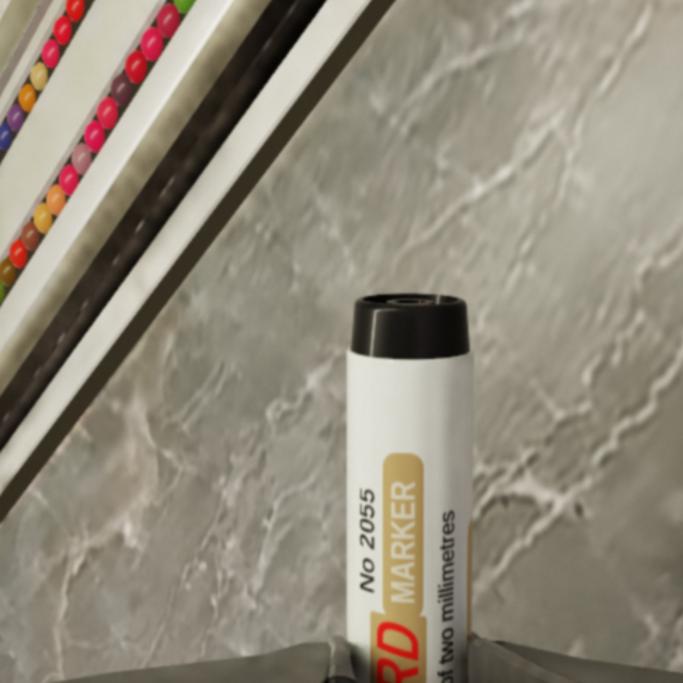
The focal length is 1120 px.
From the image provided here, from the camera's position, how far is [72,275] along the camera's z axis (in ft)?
0.987

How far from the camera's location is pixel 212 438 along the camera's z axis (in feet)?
0.819

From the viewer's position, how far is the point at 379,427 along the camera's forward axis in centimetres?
11.9

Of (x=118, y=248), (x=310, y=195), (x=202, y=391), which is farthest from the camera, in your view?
(x=118, y=248)

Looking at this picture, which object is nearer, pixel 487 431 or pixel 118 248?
pixel 487 431

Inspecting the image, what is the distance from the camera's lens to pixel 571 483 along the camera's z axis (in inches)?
7.43

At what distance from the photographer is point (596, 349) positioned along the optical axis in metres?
0.184

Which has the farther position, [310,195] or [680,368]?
[310,195]

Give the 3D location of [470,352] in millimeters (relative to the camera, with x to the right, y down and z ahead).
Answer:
(14, 1, 121)

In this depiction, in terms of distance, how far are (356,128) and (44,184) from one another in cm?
11.6

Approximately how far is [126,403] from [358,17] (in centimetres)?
10.6

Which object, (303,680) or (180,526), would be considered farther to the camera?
(180,526)

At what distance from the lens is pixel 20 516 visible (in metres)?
0.305

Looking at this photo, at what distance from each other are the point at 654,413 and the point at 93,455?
0.498 feet

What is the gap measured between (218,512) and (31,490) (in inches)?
2.93

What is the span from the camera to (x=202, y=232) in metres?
0.278

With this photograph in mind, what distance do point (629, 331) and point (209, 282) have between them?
10.1 cm

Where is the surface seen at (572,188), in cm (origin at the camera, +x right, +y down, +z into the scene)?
(3.8, -2.5, 18.4)

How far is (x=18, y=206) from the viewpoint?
0.305m

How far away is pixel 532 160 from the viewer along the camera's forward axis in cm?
18.9

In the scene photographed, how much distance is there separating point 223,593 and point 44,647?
0.077 metres

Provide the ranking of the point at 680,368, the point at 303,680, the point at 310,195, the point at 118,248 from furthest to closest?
the point at 118,248 → the point at 310,195 → the point at 680,368 → the point at 303,680

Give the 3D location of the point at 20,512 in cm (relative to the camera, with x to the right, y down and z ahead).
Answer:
(-8.6, 4.6, 30.5)
